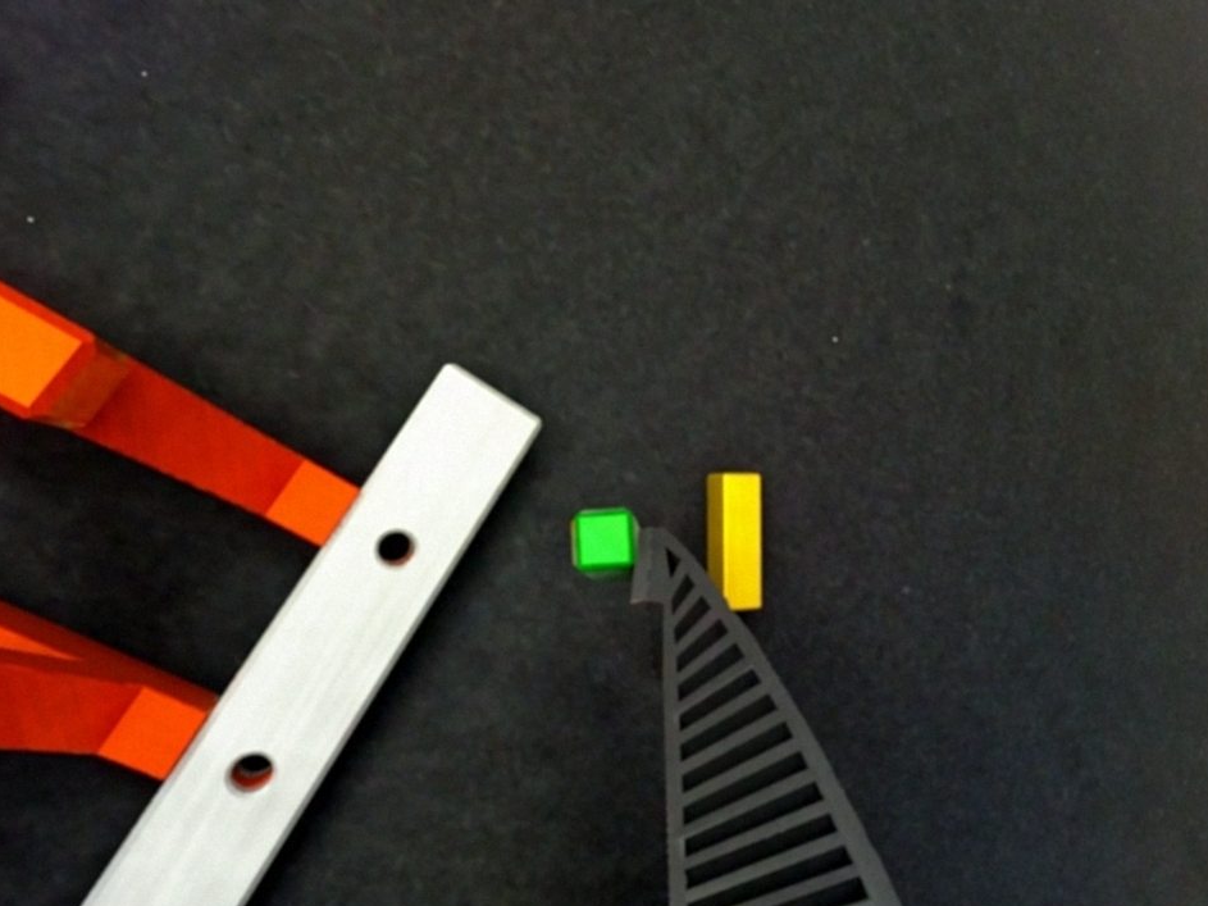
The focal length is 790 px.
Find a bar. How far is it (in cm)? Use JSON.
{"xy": [438, 491], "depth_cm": 12.5}
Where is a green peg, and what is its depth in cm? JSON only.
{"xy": [604, 540], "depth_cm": 9.9}
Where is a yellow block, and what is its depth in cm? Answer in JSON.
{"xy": [738, 569], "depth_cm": 15.1}
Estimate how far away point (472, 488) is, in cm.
12.8
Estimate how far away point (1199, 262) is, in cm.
22.6
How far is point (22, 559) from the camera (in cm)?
11.2
